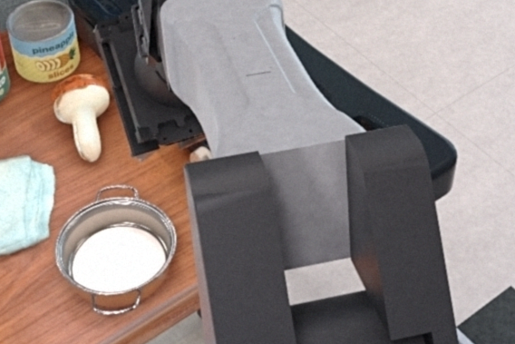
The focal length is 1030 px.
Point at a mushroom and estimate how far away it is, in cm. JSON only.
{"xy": [76, 108], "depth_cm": 97.5}
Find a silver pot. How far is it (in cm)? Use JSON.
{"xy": [107, 261], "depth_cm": 87.8}
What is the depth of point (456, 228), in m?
1.762
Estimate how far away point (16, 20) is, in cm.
104.8
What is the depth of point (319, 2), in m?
2.226
